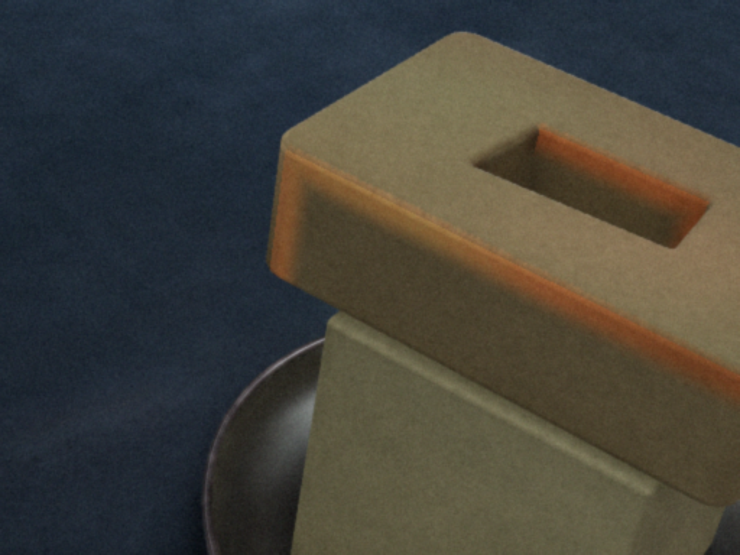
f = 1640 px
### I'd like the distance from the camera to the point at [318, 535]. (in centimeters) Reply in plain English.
The point at [318, 535] is at a depth of 34.1 centimetres.

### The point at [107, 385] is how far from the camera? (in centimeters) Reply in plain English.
The point at [107, 385] is at a depth of 39.2 centimetres.

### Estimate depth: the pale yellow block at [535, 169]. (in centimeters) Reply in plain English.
Measured from the camera, the pale yellow block at [535, 169] is 32.6 centimetres away.

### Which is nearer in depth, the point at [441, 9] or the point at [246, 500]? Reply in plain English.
In this photo, of the point at [441, 9] and the point at [246, 500], the one closer to the camera is the point at [246, 500].

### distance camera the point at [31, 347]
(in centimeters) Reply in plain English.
The camera's distance to the point at [31, 347] comes out to 39.9 centimetres.

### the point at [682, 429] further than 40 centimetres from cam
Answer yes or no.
No

